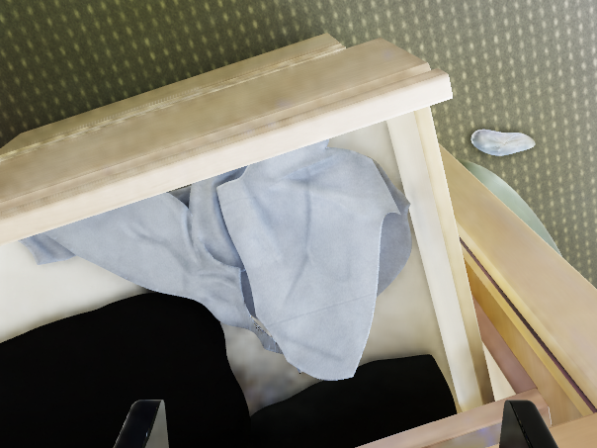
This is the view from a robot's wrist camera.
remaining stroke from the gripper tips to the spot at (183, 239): 38.3 cm
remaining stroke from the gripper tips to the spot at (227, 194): 37.7 cm
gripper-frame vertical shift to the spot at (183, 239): down by 11.3 cm
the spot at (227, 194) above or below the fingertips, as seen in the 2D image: above
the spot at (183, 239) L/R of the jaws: left
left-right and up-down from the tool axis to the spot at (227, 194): left by 8.9 cm, down by 6.4 cm
